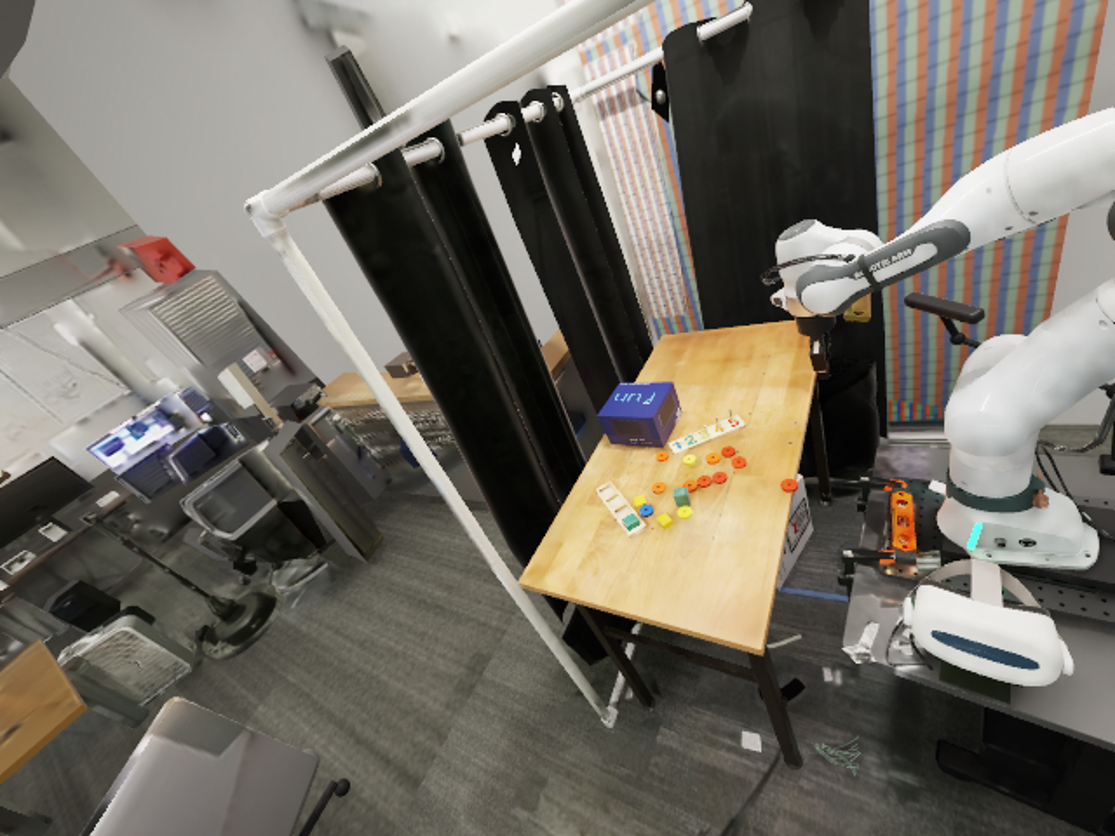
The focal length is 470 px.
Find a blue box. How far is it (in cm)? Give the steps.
Location: (647, 411)
Endpoints: (601, 410), (675, 410)
Size in the image = 675 - 601 = 74 px
Actual size ~ 22.5 cm
Distance = focal length * actual size / size in the image = 470 * 22.5 / 74 = 142.9 cm
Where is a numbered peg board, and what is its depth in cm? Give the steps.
Location: (680, 448)
Endpoints: (670, 447), (740, 417)
Size in the image = sqrt((740 - 670)**2 + (447 - 417)**2) = 76 px
Actual size ~ 21.7 cm
Distance = focal length * actual size / size in the image = 470 * 21.7 / 76 = 134.2 cm
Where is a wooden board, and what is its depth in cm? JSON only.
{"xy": [612, 500], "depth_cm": 129.6}
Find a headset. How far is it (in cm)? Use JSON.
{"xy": [1040, 660], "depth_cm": 65.0}
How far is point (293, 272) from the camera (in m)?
0.809
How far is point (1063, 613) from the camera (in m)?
0.809
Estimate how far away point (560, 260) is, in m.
1.593
